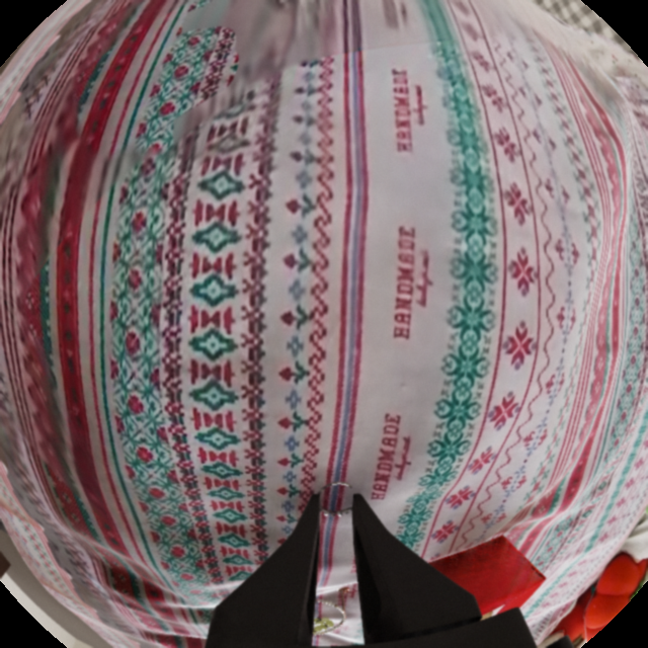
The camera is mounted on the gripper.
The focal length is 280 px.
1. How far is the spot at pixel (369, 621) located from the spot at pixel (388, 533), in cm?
approx. 4.2 cm
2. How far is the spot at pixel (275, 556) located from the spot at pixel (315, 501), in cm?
approx. 4.0 cm
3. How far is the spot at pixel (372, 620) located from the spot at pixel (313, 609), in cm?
approx. 2.2 cm
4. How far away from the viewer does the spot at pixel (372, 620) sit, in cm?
approx. 6.2 cm
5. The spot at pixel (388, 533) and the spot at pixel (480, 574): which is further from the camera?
the spot at pixel (480, 574)
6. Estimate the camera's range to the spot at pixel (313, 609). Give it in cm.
approx. 6.7 cm
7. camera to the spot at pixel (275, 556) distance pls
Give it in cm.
approx. 6.1 cm
